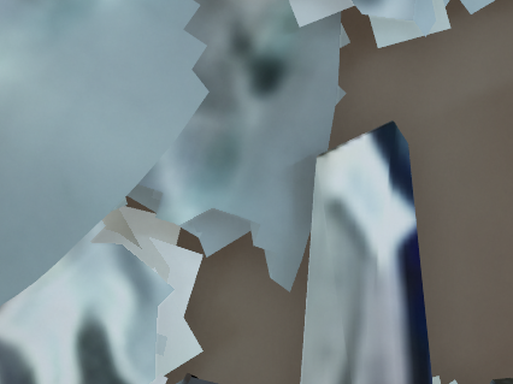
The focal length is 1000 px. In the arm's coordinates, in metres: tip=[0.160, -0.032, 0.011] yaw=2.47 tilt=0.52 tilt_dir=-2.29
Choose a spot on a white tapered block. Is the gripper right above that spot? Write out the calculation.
White tapered block: pixel (375, 383)
Spot straight below the gripper: (337, 324)
Offset right in the picture ≈ 0.005 m
Offset up in the picture ≈ -0.008 m
Picture right, in the arm's axes = (cos(yaw), sin(yaw)) = (cos(2.47), sin(2.47)) = (-0.783, 0.622)
Picture up, in the arm's axes = (-sin(yaw), cos(yaw)) = (-0.622, -0.783)
Move = offset right * picture right + offset up * picture up = 0.005 * (-0.783, 0.622) + (-0.008) * (-0.622, -0.783) = (0.001, 0.009) m
Target = tip + move = (0.160, -0.032) + (0.001, 0.009) = (0.161, -0.023) m
Distance to move = sqrt(0.001^2 + 0.009^2) = 0.009 m
Lined up (within 0.02 m)? 0.009 < 0.02, so yes
